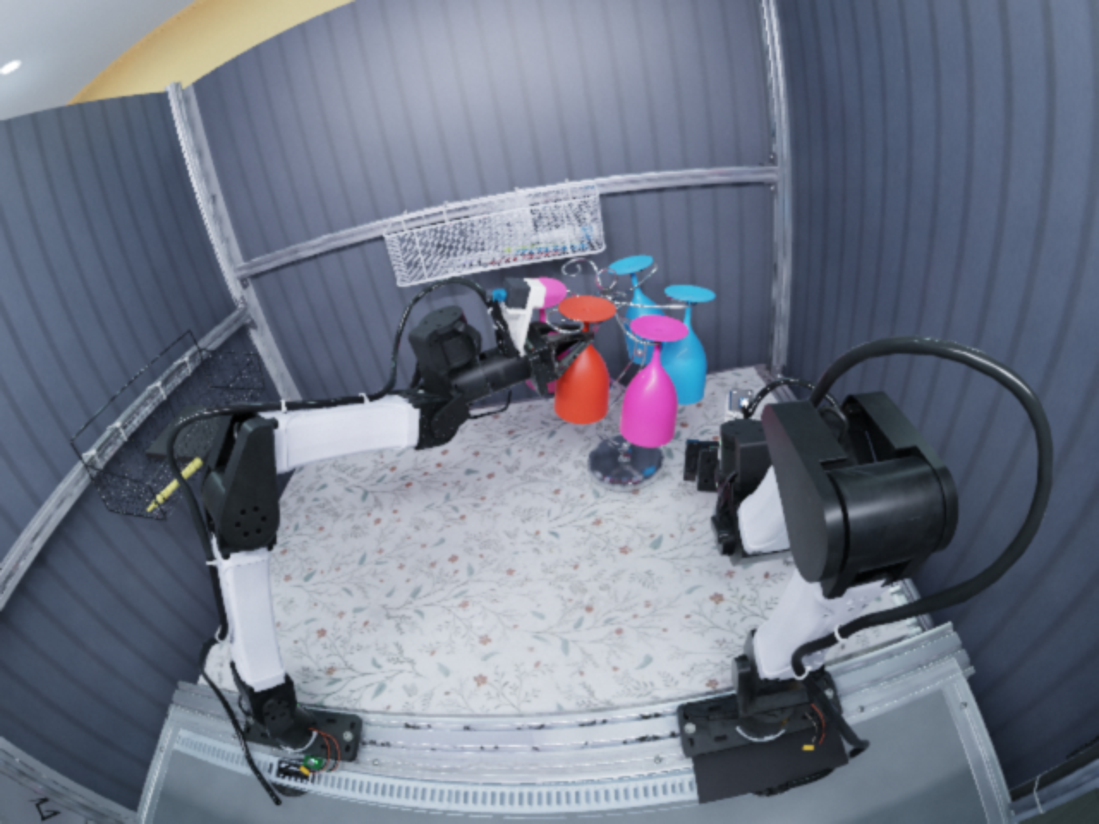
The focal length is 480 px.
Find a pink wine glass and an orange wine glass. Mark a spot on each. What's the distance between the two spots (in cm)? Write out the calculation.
Pink wine glass: pixel (649, 418), depth ≈ 63.9 cm
Orange wine glass: pixel (584, 395), depth ≈ 66.4 cm
Difference in the image plane ≈ 9.2 cm
Depth difference = 66.4 - 63.9 = 2.5 cm
Distance = sqrt(difference in the image plane^2 + depth difference^2) = sqrt(9.2^2 + 2.5^2) = 9.5 cm
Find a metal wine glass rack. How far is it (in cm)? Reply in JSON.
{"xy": [641, 467], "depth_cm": 82.4}
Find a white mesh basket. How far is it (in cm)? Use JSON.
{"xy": [493, 266], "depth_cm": 82.7}
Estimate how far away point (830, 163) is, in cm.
64.2
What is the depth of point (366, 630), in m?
0.654
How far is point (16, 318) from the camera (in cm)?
36.8
